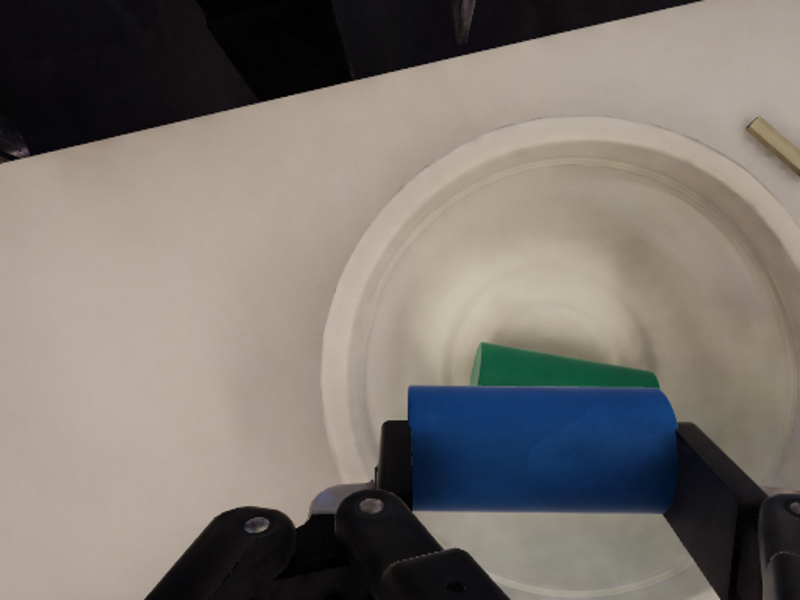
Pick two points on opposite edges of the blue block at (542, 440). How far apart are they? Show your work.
Actual span ≈ 2.9 cm
Edge pixels: (542, 512), (543, 386)
Span in pixels = √((543 - 542)² + (512 - 386)²) = 126 px
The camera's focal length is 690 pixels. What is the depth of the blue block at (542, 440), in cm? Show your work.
Depth = focal length · actual span / span in pixels = 690 · 2.9 / 126 = 15.9 cm
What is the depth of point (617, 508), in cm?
15.5
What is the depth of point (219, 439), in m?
0.263
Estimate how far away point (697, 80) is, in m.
0.265
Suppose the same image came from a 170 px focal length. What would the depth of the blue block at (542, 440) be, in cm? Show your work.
Depth = focal length · actual span / span in pixels = 170 · 2.9 / 126 = 3.9 cm
